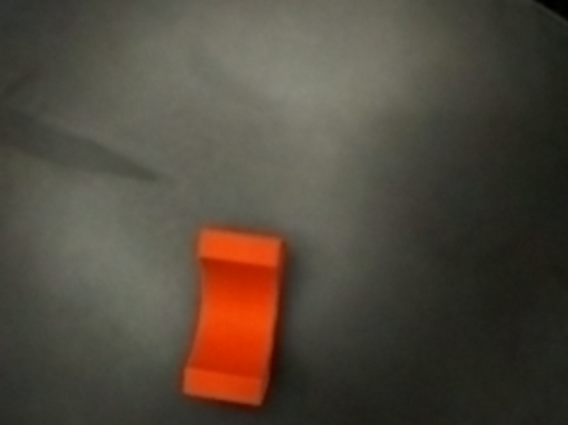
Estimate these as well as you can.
1. Seen from the camera, which is farther off, the orange block at (x=227, y=261) or point (x=429, y=55)?
[a] point (x=429, y=55)
[b] the orange block at (x=227, y=261)
[a] point (x=429, y=55)
2. please estimate depth for point (x=146, y=30)
[a] 0.216 metres
[b] 0.468 metres
[a] 0.216 metres
3. Please verify whether the lens is less than 0.4 metres from point (x=70, y=59).
[a] No
[b] Yes
[b] Yes
4. Please determine how far apart point (x=146, y=30) and the orange block at (x=227, y=261) are.
[a] 0.118 metres
[b] 0.077 metres
[c] 0.284 metres
[d] 0.183 metres
[a] 0.118 metres
5. What's the camera depth reading for point (x=499, y=249)?
[a] 0.349 metres
[b] 0.199 metres
[b] 0.199 metres
6. Compute the depth of point (x=117, y=156) in camera coordinates.
[a] 0.332 metres
[b] 0.212 metres
[c] 0.520 metres
[d] 0.135 metres
[b] 0.212 metres
7. Depth estimate for point (x=74, y=286), please.
[a] 0.319 metres
[b] 0.209 metres
[c] 0.137 metres
[b] 0.209 metres
8. how far is it point (x=70, y=59) to point (x=499, y=249)
[a] 0.396 metres
[b] 0.214 metres
[b] 0.214 metres
